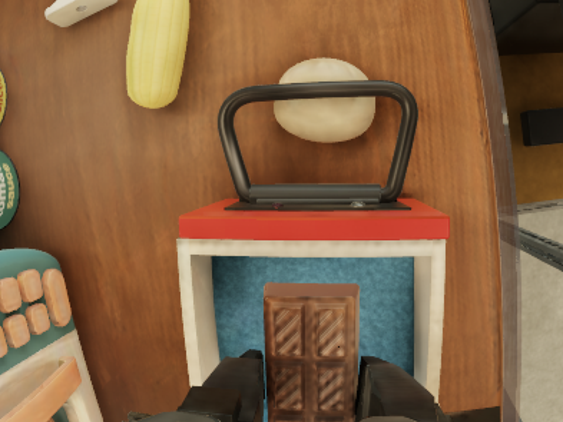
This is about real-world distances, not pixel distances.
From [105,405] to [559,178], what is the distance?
2.490 feet

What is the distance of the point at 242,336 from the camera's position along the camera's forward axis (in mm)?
225

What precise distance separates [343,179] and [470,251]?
0.088 meters

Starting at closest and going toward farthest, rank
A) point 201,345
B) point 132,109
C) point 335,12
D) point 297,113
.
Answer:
1. point 201,345
2. point 297,113
3. point 335,12
4. point 132,109

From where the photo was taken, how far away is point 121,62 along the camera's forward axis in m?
0.274

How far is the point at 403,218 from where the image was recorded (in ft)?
0.583

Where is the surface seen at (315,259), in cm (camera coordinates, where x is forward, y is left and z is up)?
(22.7, -1.7, -2.4)

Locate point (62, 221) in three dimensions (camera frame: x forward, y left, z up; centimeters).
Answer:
(29.2, 15.0, -0.9)

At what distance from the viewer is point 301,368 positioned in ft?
0.459

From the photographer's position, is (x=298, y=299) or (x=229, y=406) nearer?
(x=229, y=406)

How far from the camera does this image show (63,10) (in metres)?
0.254

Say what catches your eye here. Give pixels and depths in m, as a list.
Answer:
- red-fronted drawer (215,232): 0.188 m

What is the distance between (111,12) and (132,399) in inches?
10.46

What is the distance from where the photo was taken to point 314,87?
0.218 meters

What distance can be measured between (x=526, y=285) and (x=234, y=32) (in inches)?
34.69

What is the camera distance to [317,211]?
20.2 centimetres

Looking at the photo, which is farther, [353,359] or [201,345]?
[201,345]

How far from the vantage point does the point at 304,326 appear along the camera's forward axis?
14.0 centimetres
